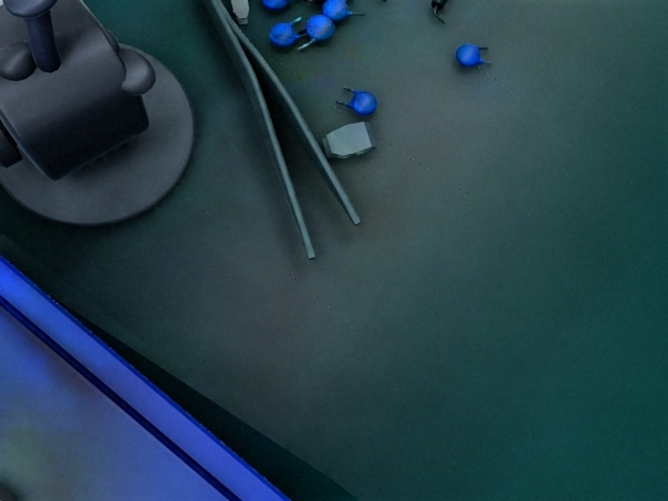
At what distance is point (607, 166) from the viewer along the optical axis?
20.8 cm

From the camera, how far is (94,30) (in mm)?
149

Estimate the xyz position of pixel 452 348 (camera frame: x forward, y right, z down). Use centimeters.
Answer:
(18.9, 3.2, 2.6)

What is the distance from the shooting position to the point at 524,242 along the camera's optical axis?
0.653ft

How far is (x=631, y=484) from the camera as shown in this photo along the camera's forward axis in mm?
184

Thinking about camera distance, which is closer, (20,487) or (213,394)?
(20,487)

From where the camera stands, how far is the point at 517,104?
0.21 metres

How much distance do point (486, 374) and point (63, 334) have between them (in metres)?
0.11

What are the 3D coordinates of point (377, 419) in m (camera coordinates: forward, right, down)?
(0.182, 0.011, 0.044)

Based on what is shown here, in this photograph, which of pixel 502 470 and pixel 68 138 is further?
pixel 502 470

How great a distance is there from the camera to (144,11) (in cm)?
20.7

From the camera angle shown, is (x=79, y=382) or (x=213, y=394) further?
(x=213, y=394)

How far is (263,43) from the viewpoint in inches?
8.19

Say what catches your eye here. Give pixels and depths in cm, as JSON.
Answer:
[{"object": "light grey faceted block", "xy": [355, 142], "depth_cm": 19.8}, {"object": "stray blue capacitor", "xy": [467, 59], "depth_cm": 20.9}, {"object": "thin grey tweezers", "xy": [237, 44], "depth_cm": 19.5}]

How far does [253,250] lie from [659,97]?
0.13 meters

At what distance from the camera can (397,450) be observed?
0.18 metres

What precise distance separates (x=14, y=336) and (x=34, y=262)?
45 mm

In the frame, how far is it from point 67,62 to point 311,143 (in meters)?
0.07
